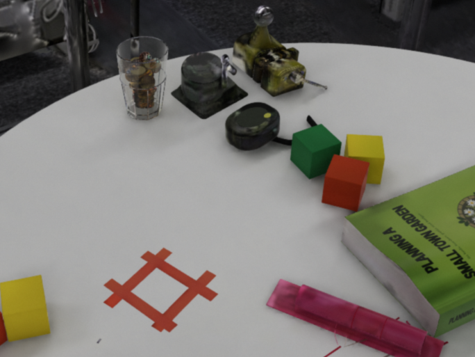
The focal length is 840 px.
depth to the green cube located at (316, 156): 46.1 inches
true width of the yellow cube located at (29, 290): 2.0 inches
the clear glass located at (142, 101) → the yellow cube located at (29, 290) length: 15.6 inches
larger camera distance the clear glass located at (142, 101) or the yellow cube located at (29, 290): the clear glass
